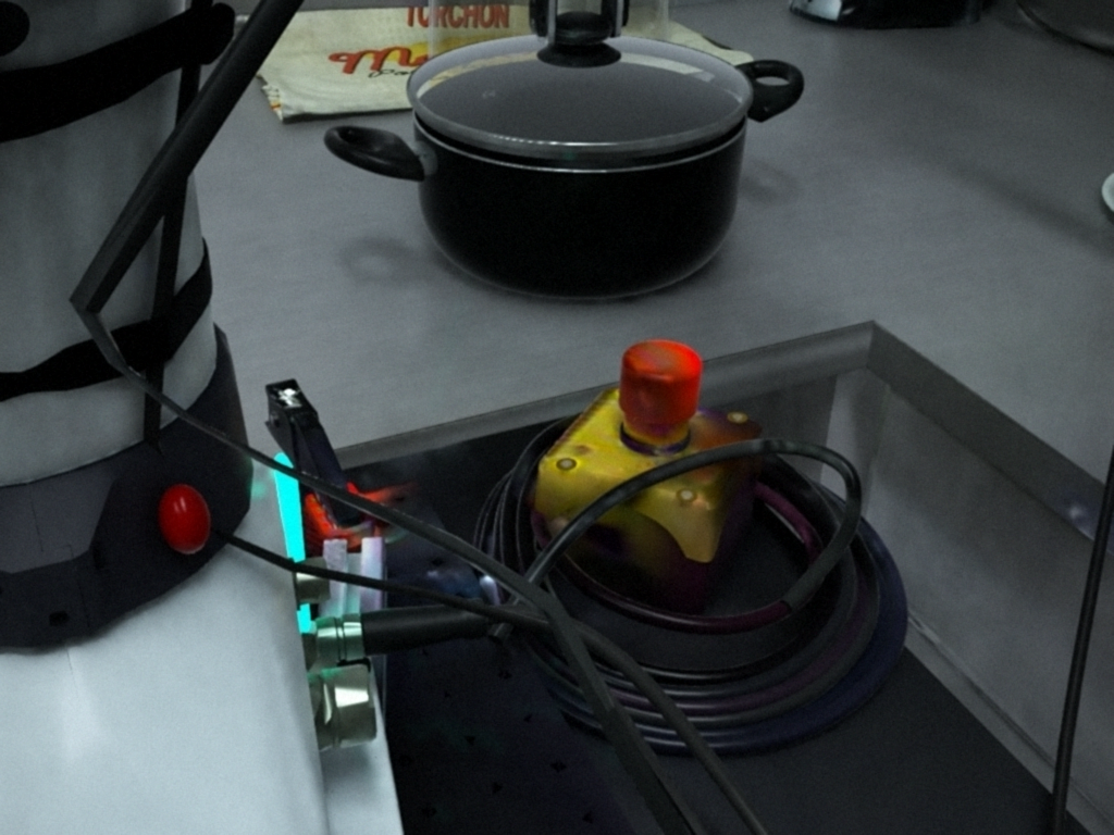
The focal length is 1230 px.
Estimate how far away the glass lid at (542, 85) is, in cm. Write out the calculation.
Actual span ≈ 24.5 cm
Edge pixels: (406, 85), (751, 85)
Span in pixels = 751 − 406 = 345 px
Distance from the camera = focal length × actual span ÷ span in pixels = 1230 × 24.5 ÷ 345 = 87.3 cm
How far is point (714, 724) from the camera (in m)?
0.474
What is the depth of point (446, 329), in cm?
83.6
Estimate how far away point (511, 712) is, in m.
0.475
